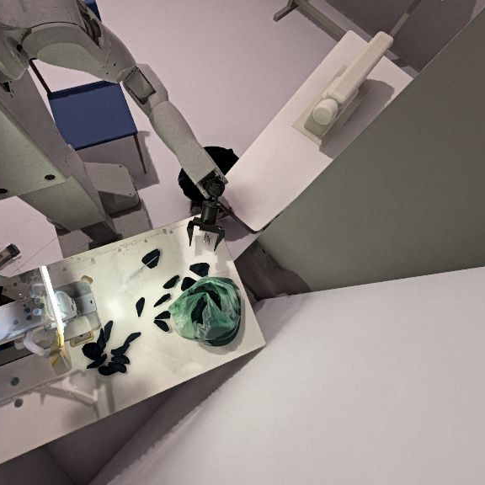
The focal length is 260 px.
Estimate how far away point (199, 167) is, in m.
0.826
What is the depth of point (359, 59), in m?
1.001
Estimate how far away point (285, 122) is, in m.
1.160
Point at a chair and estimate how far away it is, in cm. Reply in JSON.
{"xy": [109, 122], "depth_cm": 140.4}
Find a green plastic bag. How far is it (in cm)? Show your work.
Location: (205, 300)
Opposite edges: (168, 311), (240, 311)
Apparent size = 240 - 168 = 72 px
Actual size ≈ 23.9 cm
Depth = focal length × actual size / apparent size = 260 × 23.9 / 72 = 86.3 cm
